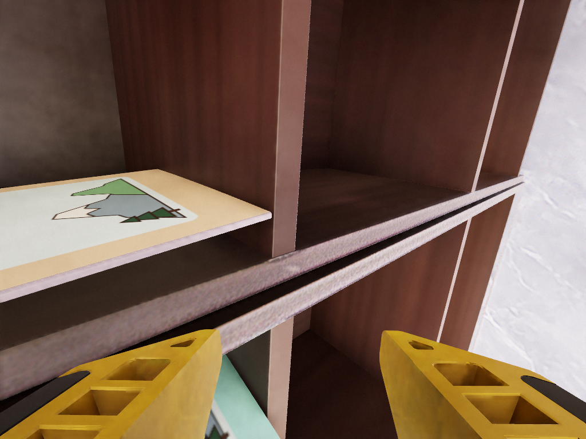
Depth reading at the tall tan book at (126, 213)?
5.7 inches

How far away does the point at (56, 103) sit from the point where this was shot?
11.1 inches

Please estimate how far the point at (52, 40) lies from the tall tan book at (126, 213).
10.0 inches

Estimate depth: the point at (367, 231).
8.8 inches

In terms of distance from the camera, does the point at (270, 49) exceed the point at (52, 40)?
no

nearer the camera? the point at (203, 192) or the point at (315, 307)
the point at (203, 192)

